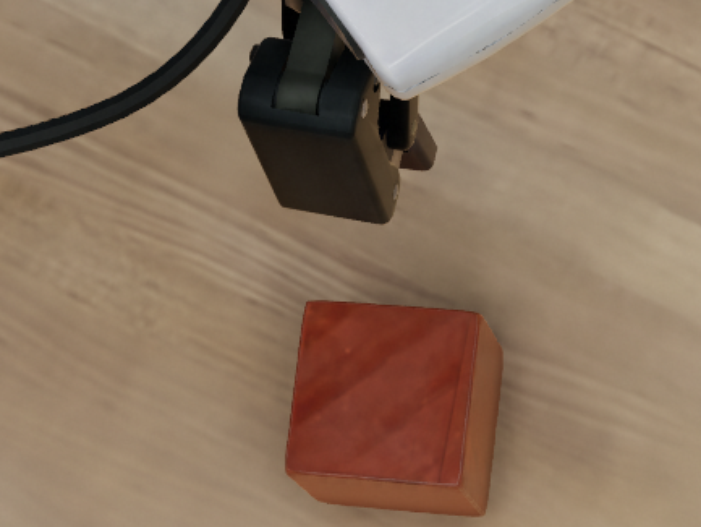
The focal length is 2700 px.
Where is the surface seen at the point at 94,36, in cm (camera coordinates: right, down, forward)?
(-7.9, -7.0, 83.7)

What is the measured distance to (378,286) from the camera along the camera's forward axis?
0.800m

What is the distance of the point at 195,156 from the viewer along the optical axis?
0.821m

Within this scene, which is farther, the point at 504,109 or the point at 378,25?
the point at 504,109

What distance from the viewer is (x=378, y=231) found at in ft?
2.640

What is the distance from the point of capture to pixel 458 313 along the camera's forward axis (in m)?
0.740

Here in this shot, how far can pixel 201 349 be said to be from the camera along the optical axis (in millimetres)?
806

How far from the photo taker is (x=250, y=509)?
2.593 ft

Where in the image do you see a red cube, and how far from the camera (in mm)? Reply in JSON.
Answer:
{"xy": [381, 391], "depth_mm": 739}

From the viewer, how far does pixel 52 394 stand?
2.660 ft

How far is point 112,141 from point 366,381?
136mm

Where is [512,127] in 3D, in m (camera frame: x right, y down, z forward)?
(0.048, -0.040, 0.805)

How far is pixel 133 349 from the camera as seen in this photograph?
0.810 m

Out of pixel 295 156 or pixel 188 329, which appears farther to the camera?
pixel 188 329

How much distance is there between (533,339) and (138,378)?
0.119 meters

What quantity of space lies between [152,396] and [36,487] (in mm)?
44

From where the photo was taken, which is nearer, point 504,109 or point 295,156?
point 295,156

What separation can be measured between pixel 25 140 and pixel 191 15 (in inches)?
11.50
